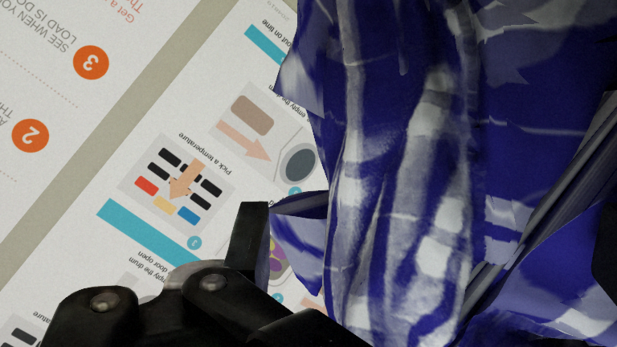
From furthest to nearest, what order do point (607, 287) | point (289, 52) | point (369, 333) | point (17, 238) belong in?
point (17, 238) → point (289, 52) → point (369, 333) → point (607, 287)

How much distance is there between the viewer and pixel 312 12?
0.631ft

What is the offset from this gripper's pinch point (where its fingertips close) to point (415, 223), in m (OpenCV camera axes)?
(-0.002, 0.002, 0.001)

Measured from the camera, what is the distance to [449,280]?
18.1 cm

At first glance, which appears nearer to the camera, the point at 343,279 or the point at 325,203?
the point at 343,279

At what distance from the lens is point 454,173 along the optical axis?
176 mm

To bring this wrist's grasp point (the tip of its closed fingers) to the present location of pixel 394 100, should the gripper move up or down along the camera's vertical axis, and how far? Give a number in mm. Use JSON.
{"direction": "up", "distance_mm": 33}

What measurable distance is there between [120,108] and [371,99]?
502mm

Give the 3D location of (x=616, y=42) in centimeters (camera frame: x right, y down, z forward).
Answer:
(9.3, -4.0, 18.3)

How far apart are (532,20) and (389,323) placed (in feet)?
0.318

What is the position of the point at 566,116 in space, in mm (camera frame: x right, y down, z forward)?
(76, -17, 177)

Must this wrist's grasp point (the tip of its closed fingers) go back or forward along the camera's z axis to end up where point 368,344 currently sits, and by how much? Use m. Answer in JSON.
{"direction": "back", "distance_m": 0.082}

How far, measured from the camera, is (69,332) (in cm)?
9.7

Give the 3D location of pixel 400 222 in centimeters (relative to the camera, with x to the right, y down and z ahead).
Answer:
(2.6, 1.4, 17.0)

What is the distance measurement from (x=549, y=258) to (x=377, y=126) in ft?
0.206

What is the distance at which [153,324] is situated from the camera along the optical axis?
0.108m

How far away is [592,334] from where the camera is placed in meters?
0.174

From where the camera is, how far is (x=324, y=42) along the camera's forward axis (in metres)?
0.196

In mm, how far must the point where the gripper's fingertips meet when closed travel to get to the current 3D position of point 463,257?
24

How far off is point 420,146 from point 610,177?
0.051 meters

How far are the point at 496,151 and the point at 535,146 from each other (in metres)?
0.012

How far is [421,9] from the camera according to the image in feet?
0.578

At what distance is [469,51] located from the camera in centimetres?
17.8

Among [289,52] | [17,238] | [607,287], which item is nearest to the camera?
[607,287]

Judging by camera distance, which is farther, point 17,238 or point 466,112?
point 17,238
